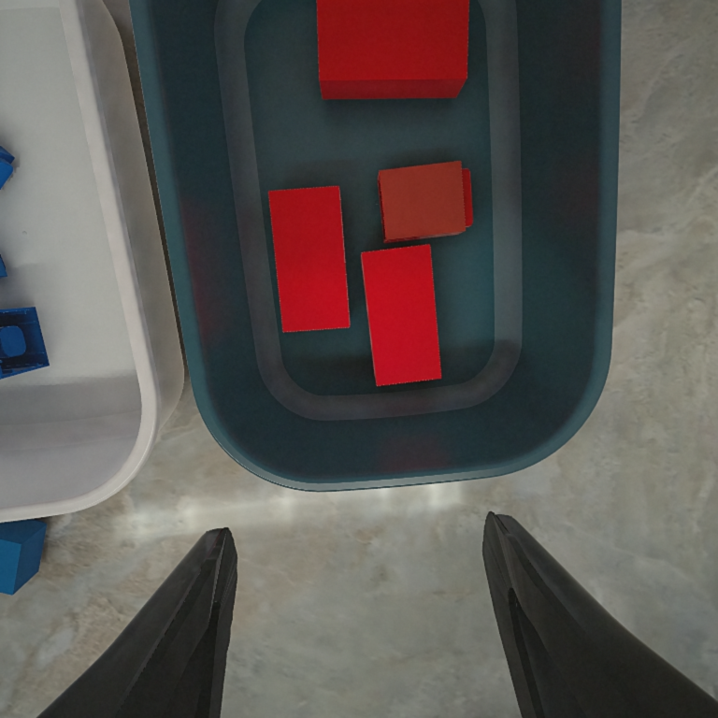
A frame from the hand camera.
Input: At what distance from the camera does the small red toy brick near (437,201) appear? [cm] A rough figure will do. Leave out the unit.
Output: 20
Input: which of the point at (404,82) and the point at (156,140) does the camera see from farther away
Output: point at (404,82)
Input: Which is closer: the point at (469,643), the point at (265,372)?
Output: point at (265,372)
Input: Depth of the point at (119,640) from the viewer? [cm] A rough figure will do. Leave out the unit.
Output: 6
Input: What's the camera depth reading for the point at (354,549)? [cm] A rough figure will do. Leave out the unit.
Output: 25
